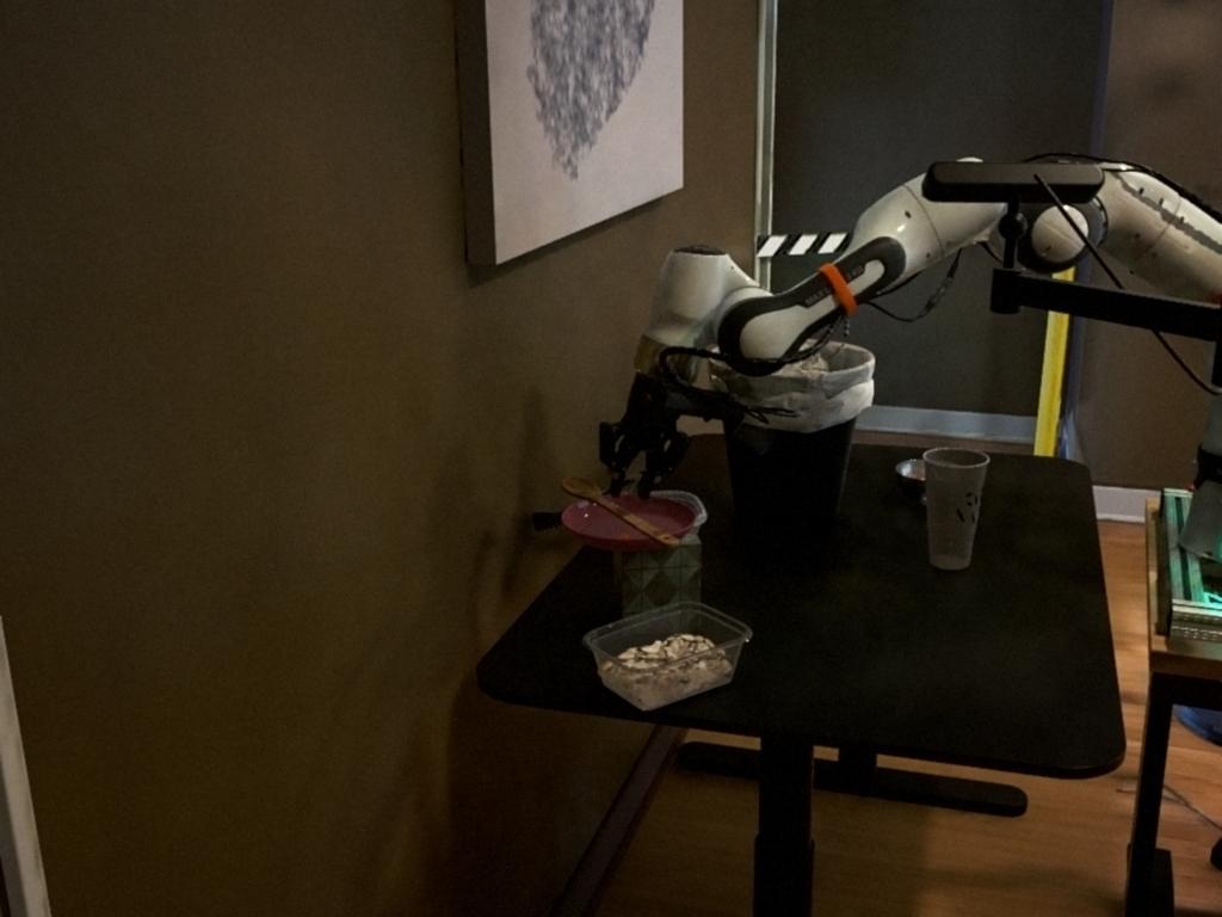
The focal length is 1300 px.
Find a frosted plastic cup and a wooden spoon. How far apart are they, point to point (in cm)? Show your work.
Frosted plastic cup: at (963, 478), depth ≈ 193.3 cm
Wooden spoon: at (575, 484), depth ≈ 191.6 cm
Gap in the image plane ≈ 57.5 cm
Depth gap = 193.3 − 191.6 = 1.7 cm
Straight-line distance = √(gap in the image plane² + depth gap²) = √(57.5² + 1.7²) = 57.5 cm
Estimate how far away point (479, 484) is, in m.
1.733
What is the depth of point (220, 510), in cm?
116.4
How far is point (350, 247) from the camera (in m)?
1.354
